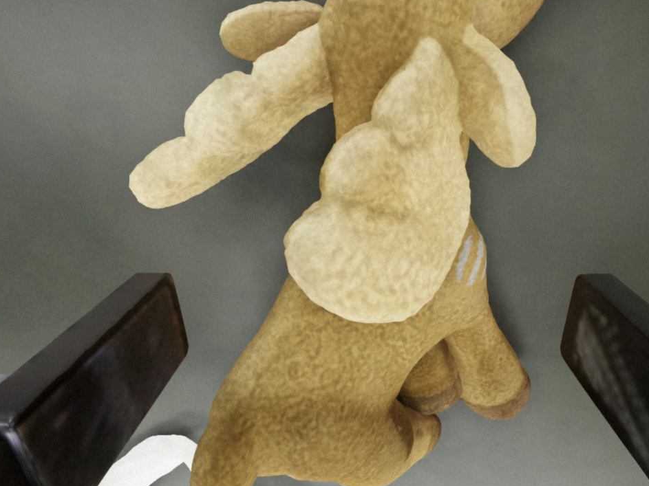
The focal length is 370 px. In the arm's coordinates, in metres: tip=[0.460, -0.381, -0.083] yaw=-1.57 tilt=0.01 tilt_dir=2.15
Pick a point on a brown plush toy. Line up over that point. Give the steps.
Brown plush toy: pixel (398, 47)
Spot straight below the gripper: (372, 261)
Offset right in the picture ≈ 0.005 m
Offset up in the picture ≈ 0.054 m
Picture right, in the arm's axes = (cos(yaw), sin(yaw)) = (cos(-1.57), sin(-1.57)) = (0.001, -1.000)
Picture up, in the arm's axes = (-sin(yaw), cos(yaw)) = (1.000, 0.001)
Move = offset right * picture right + offset up * picture up = 0.005 * (0.001, -1.000) + 0.054 * (1.000, 0.001) = (0.054, -0.005) m
Goal = tip + move = (0.460, -0.381) + (0.054, -0.005) = (0.514, -0.386) m
Length of the move = sqrt(0.054^2 + (-0.005)^2) = 0.054 m
Lined up to begin with (within 0.02 m)? 0.054 >= 0.02, so no
